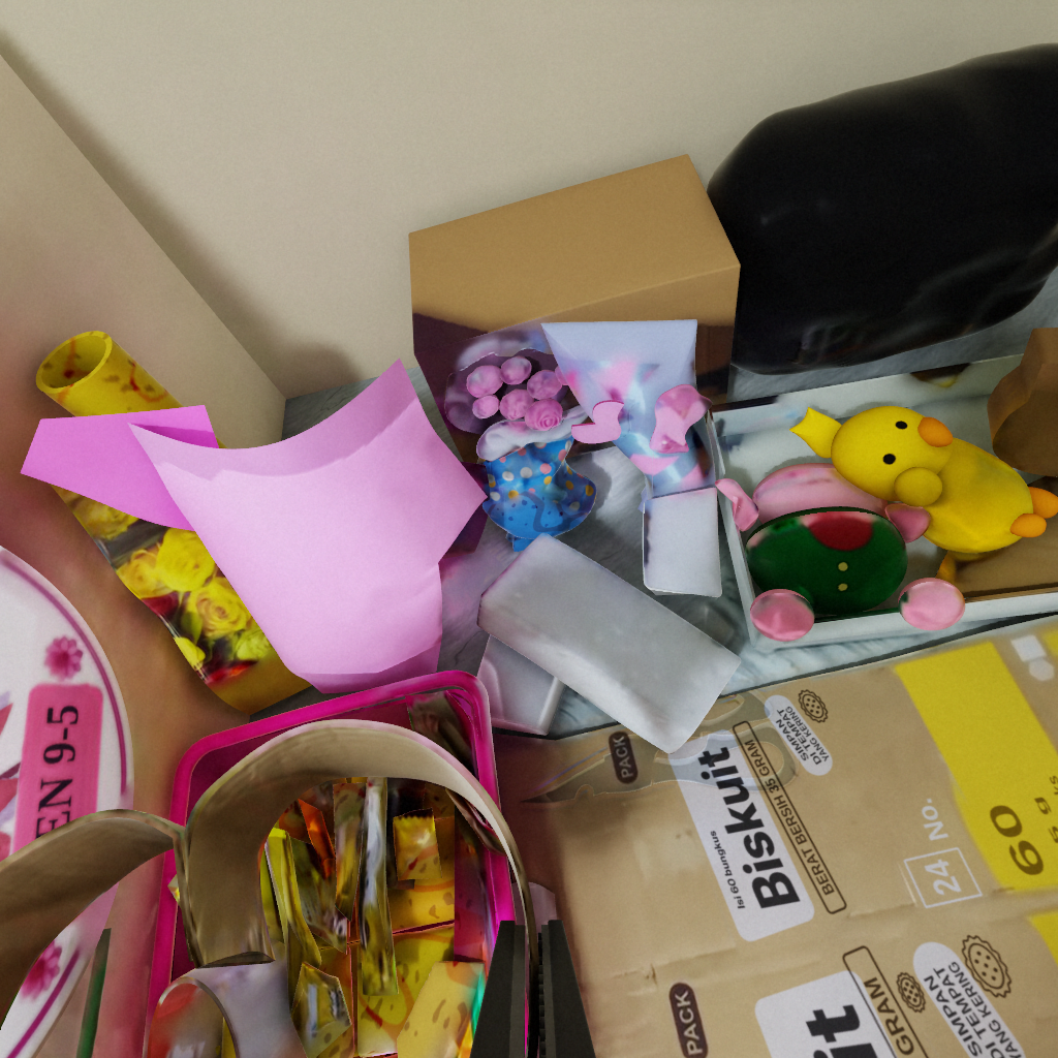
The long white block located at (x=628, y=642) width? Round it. 8 centimetres
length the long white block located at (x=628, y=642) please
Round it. 17 centimetres
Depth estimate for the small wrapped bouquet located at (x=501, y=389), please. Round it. 47 centimetres
